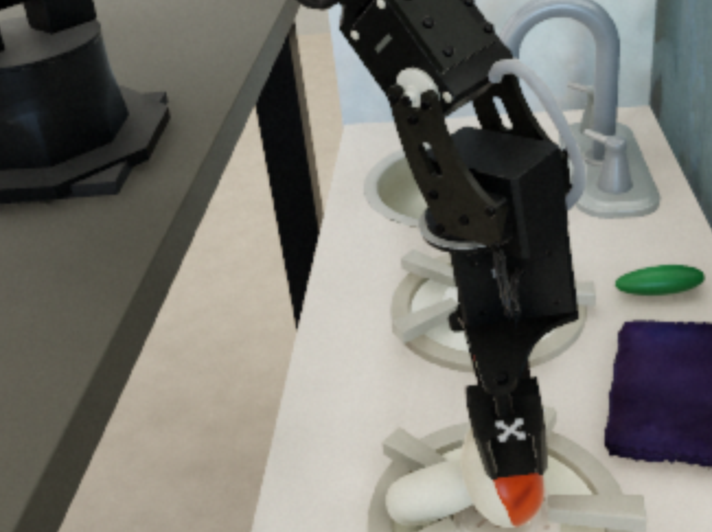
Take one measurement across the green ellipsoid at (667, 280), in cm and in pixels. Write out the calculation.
Actual size ≈ 5.5 cm
Endpoints: (618, 280), (705, 280)
Size in pixels = 705 − 618 = 87 px
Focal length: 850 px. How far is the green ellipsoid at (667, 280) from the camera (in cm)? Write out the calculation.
Distance = focal length × actual size ÷ size in pixels = 850 × 5.5 ÷ 87 = 53.7 cm
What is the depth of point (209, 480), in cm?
125.5
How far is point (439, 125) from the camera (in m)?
0.296
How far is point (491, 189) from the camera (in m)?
0.304
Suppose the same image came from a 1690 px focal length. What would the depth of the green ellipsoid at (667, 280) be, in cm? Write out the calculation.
Distance = focal length × actual size ÷ size in pixels = 1690 × 5.5 ÷ 87 = 106.8 cm
